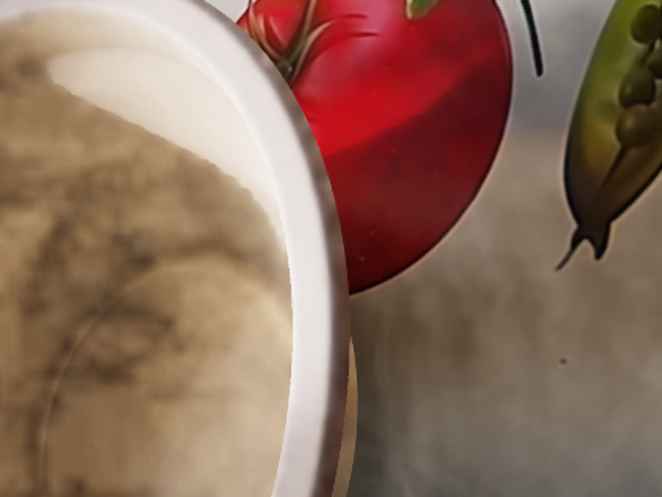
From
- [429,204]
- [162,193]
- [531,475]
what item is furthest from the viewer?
[162,193]

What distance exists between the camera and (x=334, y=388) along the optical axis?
0.096 metres

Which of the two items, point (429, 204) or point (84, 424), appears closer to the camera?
point (429, 204)

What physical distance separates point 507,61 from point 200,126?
5.4 cm

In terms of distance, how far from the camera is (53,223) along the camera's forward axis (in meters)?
0.186

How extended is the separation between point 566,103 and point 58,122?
0.090 m

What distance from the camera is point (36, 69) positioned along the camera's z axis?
0.160m

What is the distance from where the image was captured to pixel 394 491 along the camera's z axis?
14.7cm

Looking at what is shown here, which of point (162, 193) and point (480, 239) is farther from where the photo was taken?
point (162, 193)

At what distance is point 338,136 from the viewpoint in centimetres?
17.1

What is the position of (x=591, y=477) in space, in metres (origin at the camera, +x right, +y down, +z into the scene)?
(0.039, 0.034, 0.131)

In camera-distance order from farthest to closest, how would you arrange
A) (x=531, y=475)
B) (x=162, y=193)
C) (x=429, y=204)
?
(x=162, y=193), (x=429, y=204), (x=531, y=475)

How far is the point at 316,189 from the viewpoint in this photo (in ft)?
0.347

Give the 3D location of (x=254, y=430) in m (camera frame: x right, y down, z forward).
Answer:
(-0.013, 0.032, 0.157)

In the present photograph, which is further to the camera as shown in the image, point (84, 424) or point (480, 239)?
point (84, 424)

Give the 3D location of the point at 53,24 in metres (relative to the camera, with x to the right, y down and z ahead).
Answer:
(-0.044, -0.036, 0.147)

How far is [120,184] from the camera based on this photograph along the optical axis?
17.9 cm

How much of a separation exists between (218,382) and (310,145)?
2.70 inches

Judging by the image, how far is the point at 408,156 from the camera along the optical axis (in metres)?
0.161

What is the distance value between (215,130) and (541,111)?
54 mm

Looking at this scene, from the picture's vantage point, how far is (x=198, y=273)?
175 millimetres

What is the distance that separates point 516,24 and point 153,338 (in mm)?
89

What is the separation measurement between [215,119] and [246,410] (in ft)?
0.170
